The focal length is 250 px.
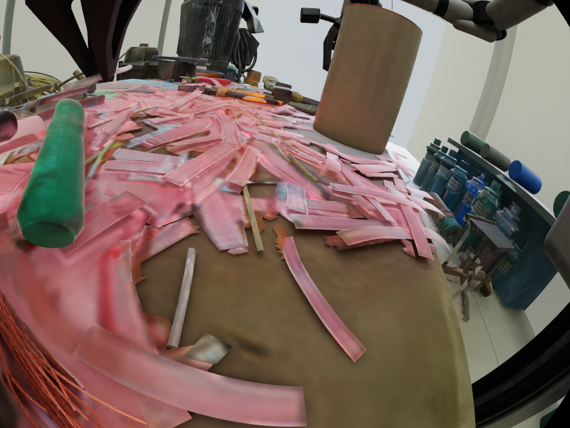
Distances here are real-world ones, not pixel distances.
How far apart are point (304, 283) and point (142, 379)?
7.1 cm

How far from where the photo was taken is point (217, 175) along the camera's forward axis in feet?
0.519

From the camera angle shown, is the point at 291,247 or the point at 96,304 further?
the point at 291,247

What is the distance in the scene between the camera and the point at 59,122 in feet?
0.377

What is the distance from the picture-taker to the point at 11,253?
0.187ft

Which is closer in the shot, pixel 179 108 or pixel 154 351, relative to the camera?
pixel 154 351

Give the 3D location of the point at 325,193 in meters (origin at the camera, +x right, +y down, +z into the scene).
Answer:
(0.029, -0.015, 0.176)

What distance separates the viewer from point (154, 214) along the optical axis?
0.109 meters

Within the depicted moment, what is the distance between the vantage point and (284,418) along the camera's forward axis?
54 mm

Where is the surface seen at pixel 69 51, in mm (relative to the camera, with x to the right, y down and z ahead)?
(-113, -88, 74)

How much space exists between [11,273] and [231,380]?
97 mm

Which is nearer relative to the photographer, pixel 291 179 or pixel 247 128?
pixel 291 179

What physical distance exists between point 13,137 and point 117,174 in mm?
132

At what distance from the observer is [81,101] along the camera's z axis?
0.697 ft

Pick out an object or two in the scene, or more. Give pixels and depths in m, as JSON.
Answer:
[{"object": "green rod", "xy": [53, 189], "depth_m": 0.066}, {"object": "pink strip", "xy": [368, 197], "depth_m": 0.181}, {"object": "large brown cylinder", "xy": [353, 93], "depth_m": 0.292}]

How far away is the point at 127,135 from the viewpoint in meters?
0.177

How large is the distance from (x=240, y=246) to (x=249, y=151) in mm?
107

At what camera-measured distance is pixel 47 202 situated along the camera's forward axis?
0.060 metres
